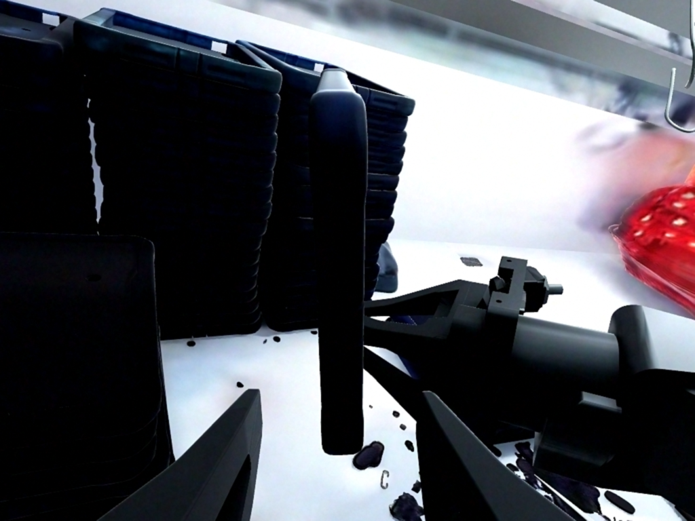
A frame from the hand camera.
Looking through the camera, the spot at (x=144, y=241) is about 14.7 in away.
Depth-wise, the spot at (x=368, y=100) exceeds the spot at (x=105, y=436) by 7.9 in.
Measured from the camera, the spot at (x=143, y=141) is 13.6 in away.
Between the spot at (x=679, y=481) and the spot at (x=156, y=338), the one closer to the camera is the spot at (x=679, y=481).
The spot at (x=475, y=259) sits 34.9 in from the camera.
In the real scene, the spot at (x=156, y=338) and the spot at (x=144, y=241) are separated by 5.1 in, point to point.
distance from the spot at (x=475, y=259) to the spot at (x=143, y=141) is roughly 27.3 in
